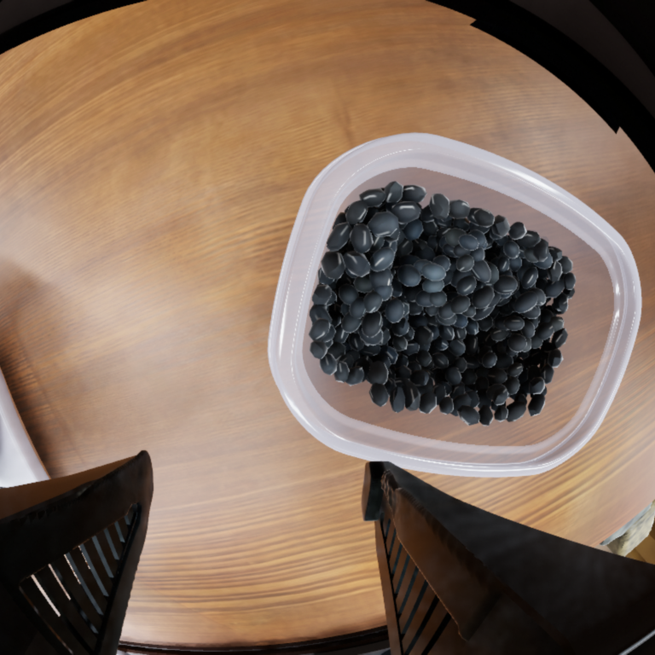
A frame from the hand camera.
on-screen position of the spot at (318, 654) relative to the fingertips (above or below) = below
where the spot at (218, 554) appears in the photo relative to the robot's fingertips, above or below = below
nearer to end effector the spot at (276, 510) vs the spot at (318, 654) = the spot at (276, 510)
